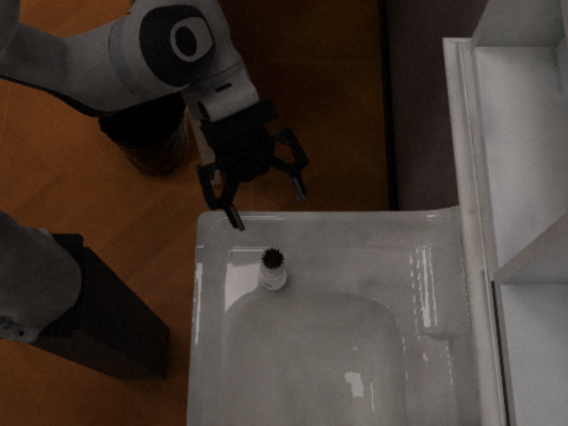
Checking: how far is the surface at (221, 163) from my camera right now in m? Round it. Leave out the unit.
0.8

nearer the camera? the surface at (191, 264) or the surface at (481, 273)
surface at (481, 273)

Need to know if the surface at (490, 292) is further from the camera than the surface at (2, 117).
no

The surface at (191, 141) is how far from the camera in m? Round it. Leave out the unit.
2.1

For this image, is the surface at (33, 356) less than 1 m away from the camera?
no

